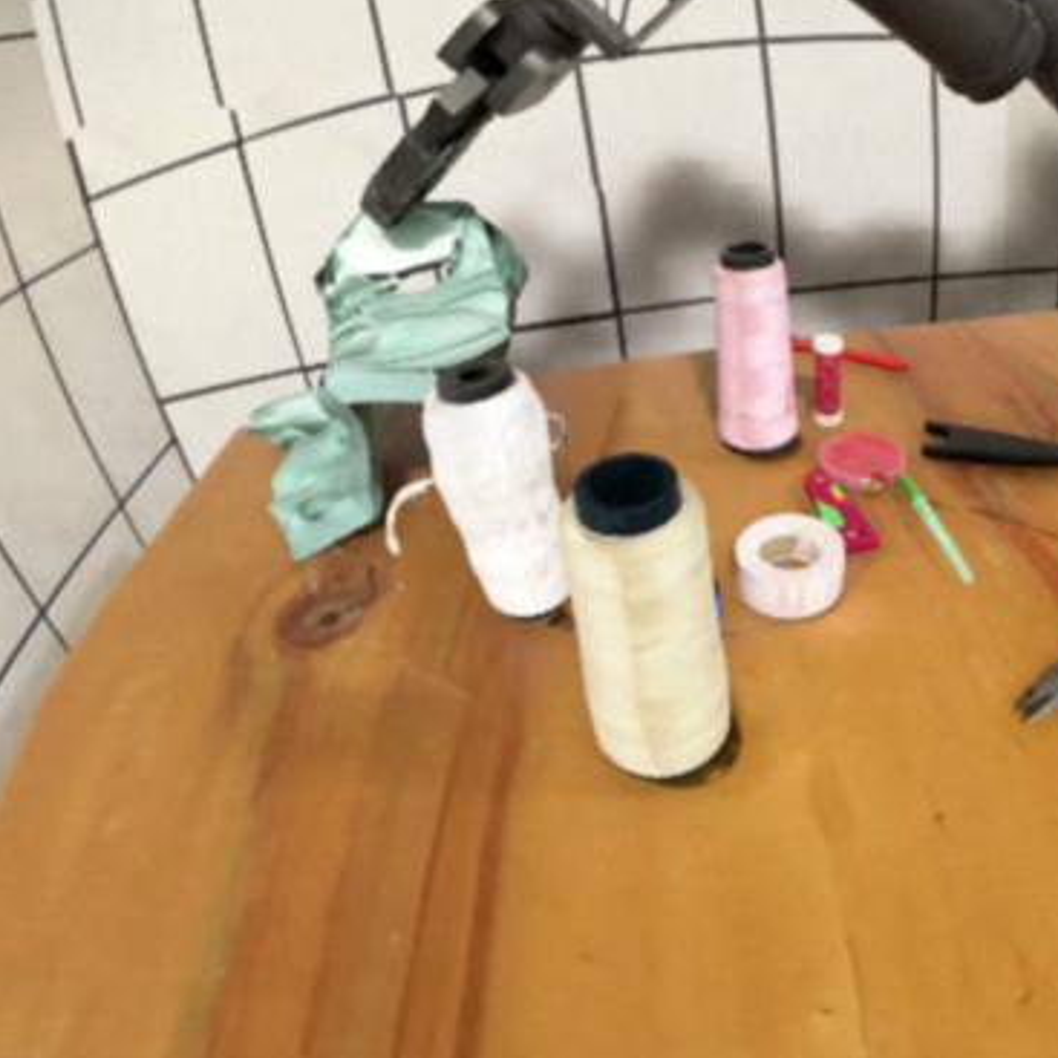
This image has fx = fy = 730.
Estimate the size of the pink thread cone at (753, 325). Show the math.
Real size: about 13.4 cm
Edges: (750, 242), (759, 458)
Size in pixels = sqrt((759 - 750)^2 + (458 - 242)^2) = 216 px
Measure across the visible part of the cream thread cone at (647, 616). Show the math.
Real size: about 4.6 cm
Edges: (577, 628), (714, 605)
Size in pixels = sqrt((714 - 577)^2 + (628 - 605)^2) = 139 px
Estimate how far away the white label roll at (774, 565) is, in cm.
34.8
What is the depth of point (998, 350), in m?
0.524
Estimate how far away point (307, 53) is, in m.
0.706
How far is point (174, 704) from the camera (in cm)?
33.9
